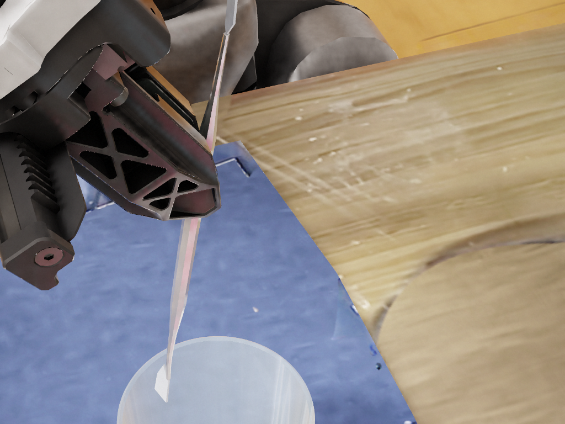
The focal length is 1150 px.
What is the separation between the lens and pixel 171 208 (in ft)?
1.045

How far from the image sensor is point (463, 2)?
1.874 m

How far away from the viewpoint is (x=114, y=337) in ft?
1.750

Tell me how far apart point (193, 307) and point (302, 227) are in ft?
0.240

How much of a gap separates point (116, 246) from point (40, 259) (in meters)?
0.328

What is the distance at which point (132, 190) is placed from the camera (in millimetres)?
300

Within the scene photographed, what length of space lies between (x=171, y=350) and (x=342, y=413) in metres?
0.142

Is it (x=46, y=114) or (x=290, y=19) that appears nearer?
(x=46, y=114)

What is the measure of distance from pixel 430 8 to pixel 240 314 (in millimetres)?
1395

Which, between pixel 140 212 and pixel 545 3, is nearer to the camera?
pixel 140 212

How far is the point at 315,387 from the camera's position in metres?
0.518

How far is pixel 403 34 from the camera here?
1816mm

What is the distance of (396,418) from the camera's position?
0.509 meters

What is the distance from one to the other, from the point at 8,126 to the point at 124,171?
5.3cm

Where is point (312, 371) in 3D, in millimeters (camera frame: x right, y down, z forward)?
(14, 72, 524)

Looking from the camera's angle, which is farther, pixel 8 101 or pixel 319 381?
pixel 319 381

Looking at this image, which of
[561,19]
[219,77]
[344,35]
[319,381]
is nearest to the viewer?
[219,77]

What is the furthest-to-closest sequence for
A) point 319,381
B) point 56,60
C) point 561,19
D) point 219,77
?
point 561,19 > point 319,381 > point 219,77 > point 56,60

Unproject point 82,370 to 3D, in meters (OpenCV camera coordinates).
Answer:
(-0.090, 0.072, 0.521)

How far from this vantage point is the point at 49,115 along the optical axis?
0.255 metres

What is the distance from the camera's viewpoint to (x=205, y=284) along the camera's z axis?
555 millimetres

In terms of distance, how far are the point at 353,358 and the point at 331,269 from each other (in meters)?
0.053

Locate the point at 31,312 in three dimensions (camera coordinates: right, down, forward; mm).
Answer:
(-118, 47, 541)
